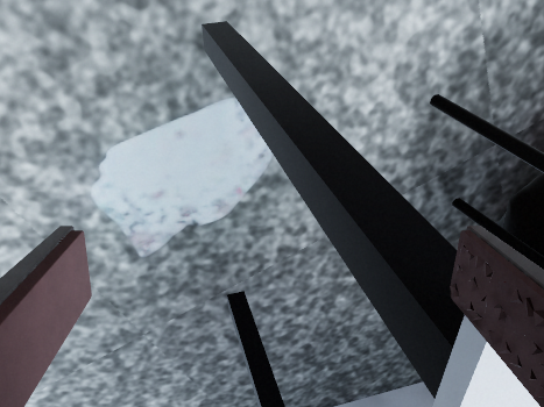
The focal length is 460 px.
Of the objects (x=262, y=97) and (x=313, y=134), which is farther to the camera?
(x=262, y=97)

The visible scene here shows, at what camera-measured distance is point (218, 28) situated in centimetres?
76.2

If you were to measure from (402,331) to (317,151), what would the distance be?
17.4 cm

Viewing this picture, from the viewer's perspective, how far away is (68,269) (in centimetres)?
10.2

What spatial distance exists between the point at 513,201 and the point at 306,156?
2.983ft

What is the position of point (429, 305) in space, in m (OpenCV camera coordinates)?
(0.083, 0.054, 0.249)

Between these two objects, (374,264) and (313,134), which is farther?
(313,134)

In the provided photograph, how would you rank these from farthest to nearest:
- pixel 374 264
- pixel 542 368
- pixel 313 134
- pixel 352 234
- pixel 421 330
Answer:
pixel 313 134, pixel 352 234, pixel 374 264, pixel 421 330, pixel 542 368

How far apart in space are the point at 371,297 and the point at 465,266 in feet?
0.654

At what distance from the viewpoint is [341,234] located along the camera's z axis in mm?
339

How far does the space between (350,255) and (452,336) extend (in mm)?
109

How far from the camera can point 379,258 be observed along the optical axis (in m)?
0.286

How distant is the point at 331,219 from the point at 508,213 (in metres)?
0.948

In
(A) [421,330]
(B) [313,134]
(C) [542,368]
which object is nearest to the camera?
(C) [542,368]

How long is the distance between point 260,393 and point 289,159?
26.04 inches

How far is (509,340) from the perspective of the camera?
9.7 centimetres

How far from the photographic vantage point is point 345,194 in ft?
1.111

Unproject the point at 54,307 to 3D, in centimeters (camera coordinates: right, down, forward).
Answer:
(-4.6, 2.2, 9.5)

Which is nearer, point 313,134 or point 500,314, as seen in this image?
point 500,314

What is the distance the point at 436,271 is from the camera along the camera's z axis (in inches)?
10.63

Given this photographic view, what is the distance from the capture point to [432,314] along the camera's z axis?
24.3 cm

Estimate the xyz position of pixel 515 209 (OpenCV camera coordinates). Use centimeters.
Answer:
(56.4, 1.5, 110.0)

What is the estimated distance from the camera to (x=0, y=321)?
0.074 m
